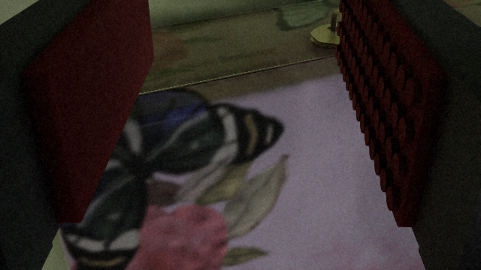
* **gripper lateral delta to the spot at 256,160:** Right: 0.4 centimetres.
* **remaining stroke from fingertips to the spot at 352,169:** 6.3 centimetres.
* **alignment offset from the tool axis to the spot at 284,156:** Right: 1.4 centimetres / down: 6.9 centimetres.
* **the spot at 256,160 distance along gripper axis:** 4.5 centimetres.
